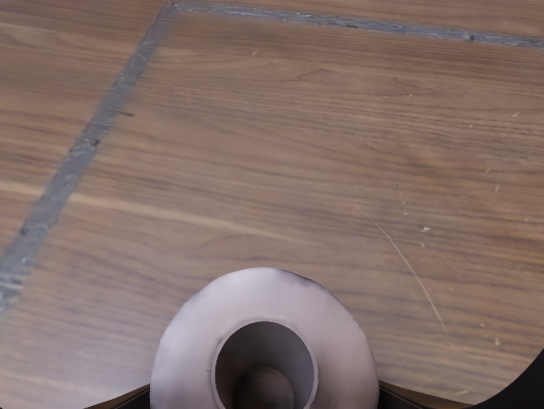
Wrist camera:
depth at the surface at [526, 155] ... 28.1 cm
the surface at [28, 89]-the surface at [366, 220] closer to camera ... the surface at [366, 220]
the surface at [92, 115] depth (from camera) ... 29.3 cm
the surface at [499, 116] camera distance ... 30.3 cm
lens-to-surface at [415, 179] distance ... 26.6 cm
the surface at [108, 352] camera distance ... 19.8 cm
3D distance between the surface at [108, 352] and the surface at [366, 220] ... 17.2 cm
